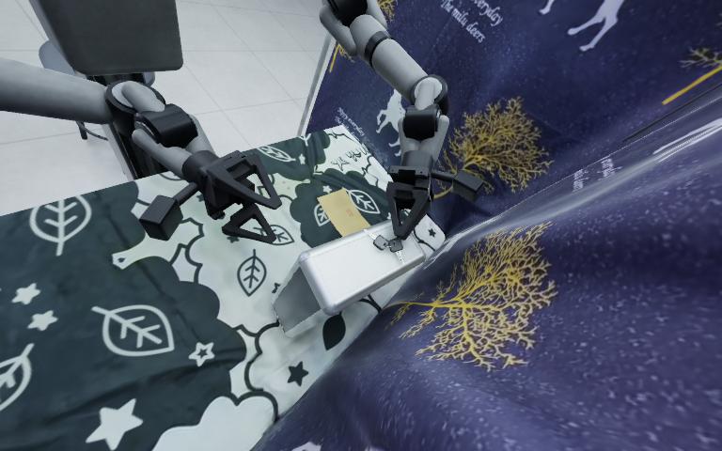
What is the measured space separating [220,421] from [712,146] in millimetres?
717

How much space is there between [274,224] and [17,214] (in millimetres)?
442

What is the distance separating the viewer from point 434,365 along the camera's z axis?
0.242m

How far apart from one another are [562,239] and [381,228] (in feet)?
0.780

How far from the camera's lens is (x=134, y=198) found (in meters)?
0.532

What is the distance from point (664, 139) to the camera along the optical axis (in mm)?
350

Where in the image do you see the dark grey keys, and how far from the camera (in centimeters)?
(382, 247), 38.7 centimeters

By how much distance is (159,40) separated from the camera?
431 millimetres

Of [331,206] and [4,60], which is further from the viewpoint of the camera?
[331,206]

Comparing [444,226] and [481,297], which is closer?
[481,297]

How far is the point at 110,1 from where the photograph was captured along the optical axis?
356 mm

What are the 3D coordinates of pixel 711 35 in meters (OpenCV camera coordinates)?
(0.586, -0.319, 0.409)

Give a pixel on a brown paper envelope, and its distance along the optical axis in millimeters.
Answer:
[346,223], 746 millimeters

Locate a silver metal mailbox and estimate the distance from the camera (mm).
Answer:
(325, 265), 340 mm

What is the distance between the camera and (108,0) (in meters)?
0.354

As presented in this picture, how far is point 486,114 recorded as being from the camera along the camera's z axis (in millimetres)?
608

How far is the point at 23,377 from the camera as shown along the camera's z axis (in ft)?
1.180

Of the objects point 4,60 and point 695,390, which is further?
point 4,60

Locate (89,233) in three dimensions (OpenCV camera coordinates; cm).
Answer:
(-52.2, 1.5, 47.1)

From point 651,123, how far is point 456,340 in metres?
0.577
